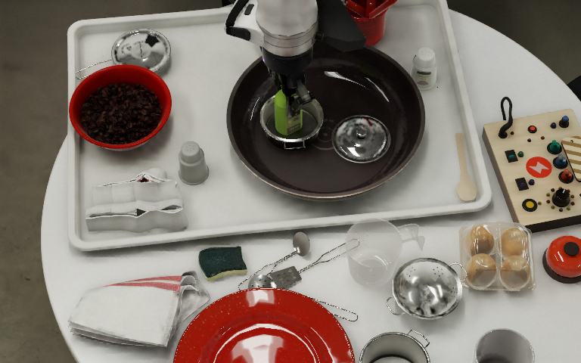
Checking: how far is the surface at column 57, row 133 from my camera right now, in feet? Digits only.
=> 9.3
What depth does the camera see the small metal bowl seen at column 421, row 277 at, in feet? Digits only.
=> 5.8
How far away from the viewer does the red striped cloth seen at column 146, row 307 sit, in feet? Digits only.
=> 5.6
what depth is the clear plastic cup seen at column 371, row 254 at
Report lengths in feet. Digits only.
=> 5.9
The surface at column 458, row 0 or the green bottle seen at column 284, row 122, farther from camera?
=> surface at column 458, row 0
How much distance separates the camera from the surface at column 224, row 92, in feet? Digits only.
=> 6.5
